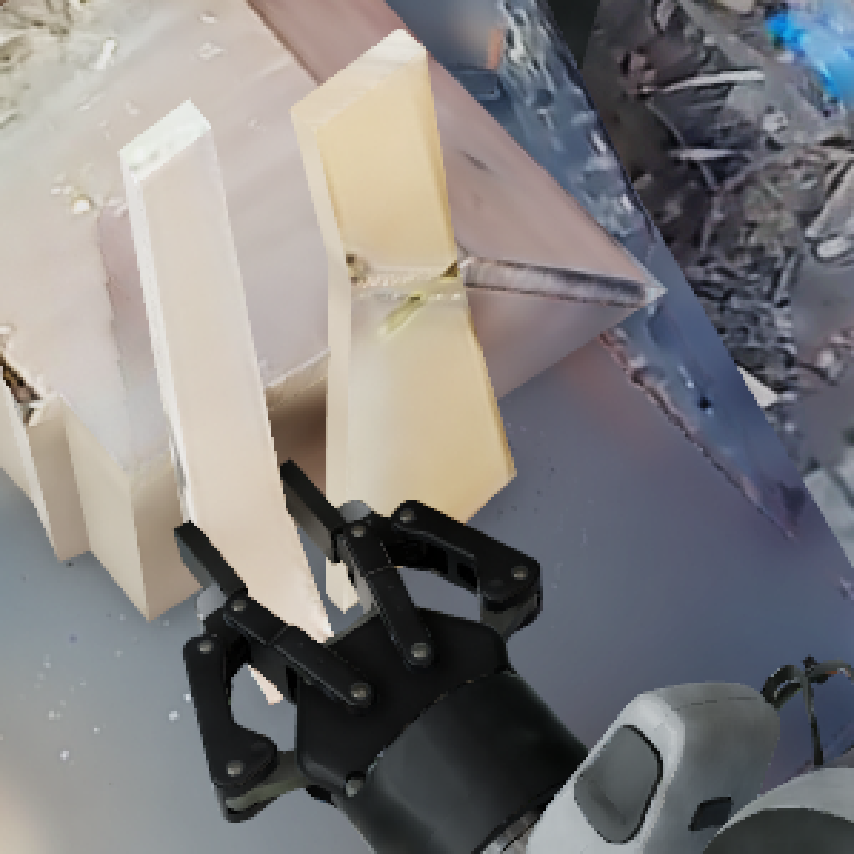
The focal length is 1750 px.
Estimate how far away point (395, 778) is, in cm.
54.9
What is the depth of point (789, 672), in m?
0.624
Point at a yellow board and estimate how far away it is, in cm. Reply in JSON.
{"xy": [441, 435], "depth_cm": 74.8}
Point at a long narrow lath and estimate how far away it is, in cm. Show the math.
Pixel: (207, 424)
Opposite edges: (160, 393), (259, 370)
Span in the image = sqrt((259 - 160)^2 + (393 - 370)^2) = 102 px
Physical span: about 3.5 cm
Distance from the camera = focal length * physical span / span in the image = 1750 * 3.5 / 102 = 60.0 cm
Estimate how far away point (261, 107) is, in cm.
73.3
